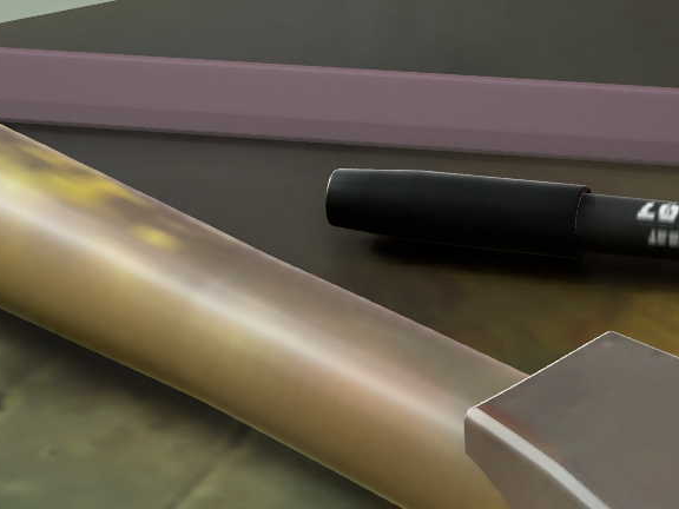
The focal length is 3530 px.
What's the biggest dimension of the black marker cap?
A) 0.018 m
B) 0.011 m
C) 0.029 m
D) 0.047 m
D
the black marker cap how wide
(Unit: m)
0.013 m
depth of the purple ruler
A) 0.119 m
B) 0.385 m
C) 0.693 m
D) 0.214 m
C
